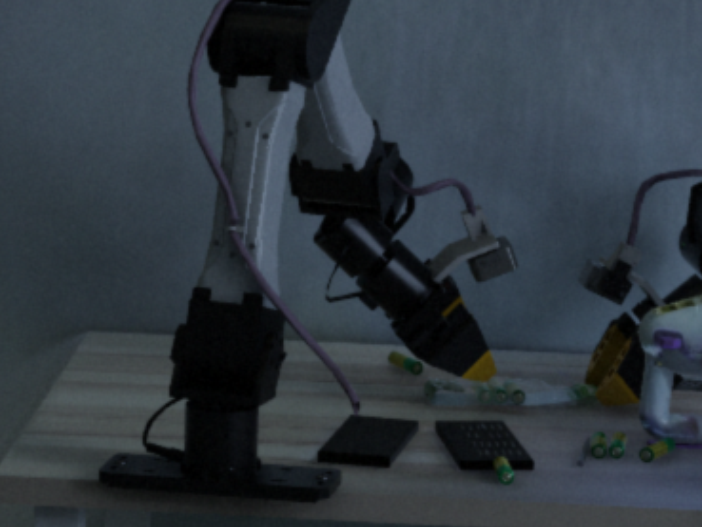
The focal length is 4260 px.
Straight-line distance, the black screwdriver bit case at pixel column 489, row 438 to the point at column 373, row 196, in cm? Answer: 25
Tell me the distance between the camera and the black case lid at pixel column 377, row 436. (in cm) Answer: 377
distance from the point at column 139, row 476 to the black case lid at pixel column 377, row 436, in cm? Answer: 26
Depth of the black screwdriver bit case at pixel column 489, row 438 from the viewer, in cm? Answer: 378
Camera-to-point at column 697, row 185 range, in cm? Answer: 394
Estimate how far the point at column 189, row 508 lies from the point at column 695, row 356 in the physical scene. (in cm) Answer: 48
